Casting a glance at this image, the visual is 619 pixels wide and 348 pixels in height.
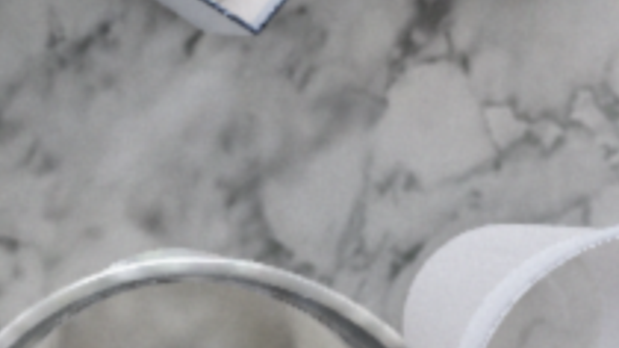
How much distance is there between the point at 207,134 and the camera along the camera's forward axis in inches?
17.82

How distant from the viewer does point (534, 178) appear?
47.5 centimetres

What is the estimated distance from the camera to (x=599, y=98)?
47.6 cm

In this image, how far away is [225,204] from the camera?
45.6 cm

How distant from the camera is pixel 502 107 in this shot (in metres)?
0.470

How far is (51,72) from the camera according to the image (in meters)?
0.441

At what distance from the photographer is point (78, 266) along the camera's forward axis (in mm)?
449

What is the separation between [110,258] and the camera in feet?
1.478

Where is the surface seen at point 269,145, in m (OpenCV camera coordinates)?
(-0.016, -0.011, 0.457)

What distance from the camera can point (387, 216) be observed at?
1.531ft
